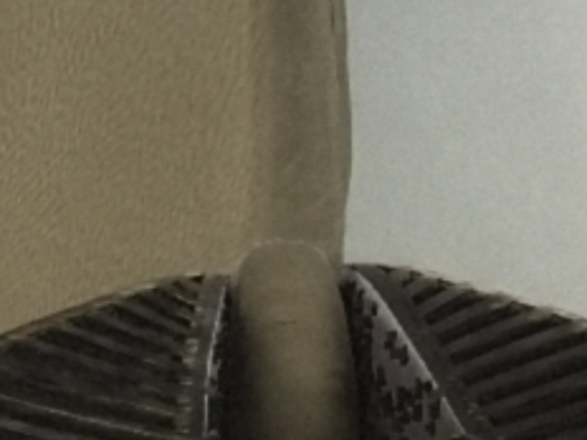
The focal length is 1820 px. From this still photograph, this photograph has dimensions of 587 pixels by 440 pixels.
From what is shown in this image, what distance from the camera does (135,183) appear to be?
22.4cm

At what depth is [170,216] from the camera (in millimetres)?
212

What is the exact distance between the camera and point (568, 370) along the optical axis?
13.5cm

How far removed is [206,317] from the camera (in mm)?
144

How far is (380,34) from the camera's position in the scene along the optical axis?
317 millimetres

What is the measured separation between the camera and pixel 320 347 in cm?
14.7

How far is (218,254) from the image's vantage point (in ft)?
0.628
